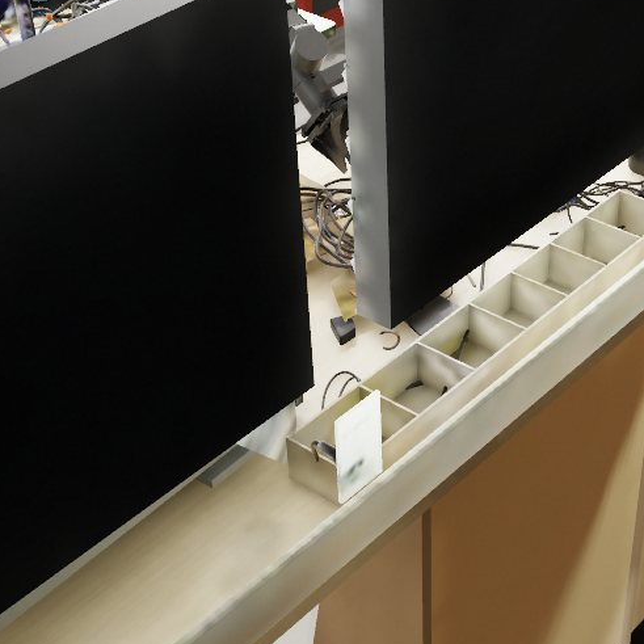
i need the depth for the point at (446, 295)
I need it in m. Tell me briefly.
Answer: Estimated at 2.10 metres.
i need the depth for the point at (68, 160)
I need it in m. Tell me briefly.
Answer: Estimated at 1.11 metres.
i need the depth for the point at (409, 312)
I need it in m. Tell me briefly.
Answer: Estimated at 1.57 metres.
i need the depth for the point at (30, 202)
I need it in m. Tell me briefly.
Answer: Estimated at 1.09 metres.
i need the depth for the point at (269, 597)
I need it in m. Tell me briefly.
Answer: Estimated at 1.55 metres.
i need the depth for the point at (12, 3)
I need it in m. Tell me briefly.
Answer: Estimated at 3.03 metres.
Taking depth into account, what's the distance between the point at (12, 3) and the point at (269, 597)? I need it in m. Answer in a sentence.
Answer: My estimate is 1.88 metres.
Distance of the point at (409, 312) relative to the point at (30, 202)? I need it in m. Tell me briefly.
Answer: About 0.59 metres apart.
